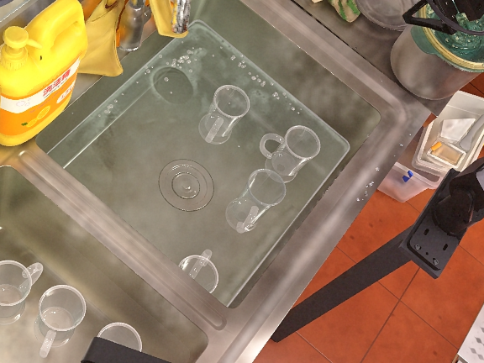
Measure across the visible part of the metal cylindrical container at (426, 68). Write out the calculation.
True span: about 14.5 cm
Opposite edges: (393, 45), (458, 90)
Span in pixels = sqrt((458 - 393)^2 + (90 - 45)^2) = 79 px
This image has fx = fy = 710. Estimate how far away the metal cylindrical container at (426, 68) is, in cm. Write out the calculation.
Depth = focal length * true span / span in pixels = 710 * 14.5 / 79 = 130.3 cm
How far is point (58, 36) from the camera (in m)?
0.993
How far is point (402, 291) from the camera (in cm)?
212.2
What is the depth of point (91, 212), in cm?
109.4
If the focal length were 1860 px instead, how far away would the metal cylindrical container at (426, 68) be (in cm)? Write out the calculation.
Depth = focal length * true span / span in pixels = 1860 * 14.5 / 79 = 341.4 cm
